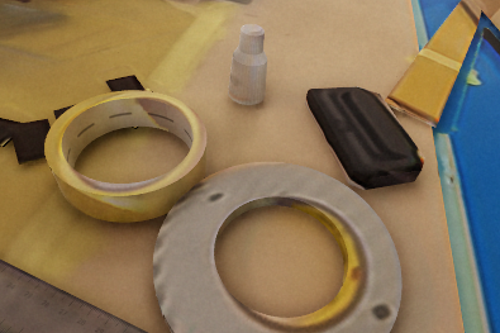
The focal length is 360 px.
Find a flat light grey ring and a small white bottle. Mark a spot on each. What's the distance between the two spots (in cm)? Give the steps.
Flat light grey ring: at (367, 319), depth ≈ 18.1 cm
Small white bottle: at (244, 81), depth ≈ 28.4 cm
Gap across the image ≈ 16.4 cm
Depth gap = 28.4 - 18.1 = 10.3 cm
Total distance = sqrt(gap across the image^2 + depth gap^2) = sqrt(16.4^2 + 10.3^2) = 19.4 cm
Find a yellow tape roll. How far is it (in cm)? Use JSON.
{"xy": [162, 108], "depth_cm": 24.5}
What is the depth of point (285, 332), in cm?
17.1
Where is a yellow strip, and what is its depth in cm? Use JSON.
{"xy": [422, 99], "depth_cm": 34.5}
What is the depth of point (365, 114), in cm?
28.9
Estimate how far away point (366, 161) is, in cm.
25.1
